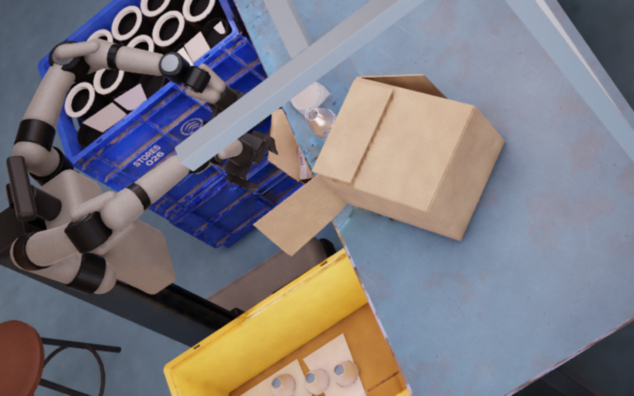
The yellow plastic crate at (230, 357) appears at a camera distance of three hundred eleven centimetres.
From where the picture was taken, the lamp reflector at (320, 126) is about two hundred eighty-five centimetres away.
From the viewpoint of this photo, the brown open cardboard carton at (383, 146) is two hundred sixty-two centimetres away.
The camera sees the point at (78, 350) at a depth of four hundred twenty-three centimetres.
